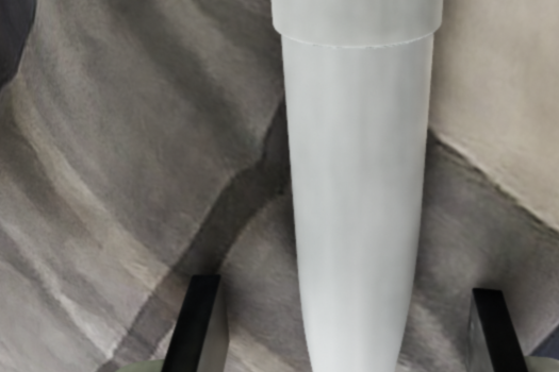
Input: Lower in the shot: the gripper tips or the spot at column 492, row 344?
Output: The spot at column 492, row 344.
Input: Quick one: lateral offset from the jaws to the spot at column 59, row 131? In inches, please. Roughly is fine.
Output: 3 in left.
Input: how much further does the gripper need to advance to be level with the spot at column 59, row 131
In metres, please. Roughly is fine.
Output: About 0.02 m.
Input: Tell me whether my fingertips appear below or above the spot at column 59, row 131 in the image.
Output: Below.
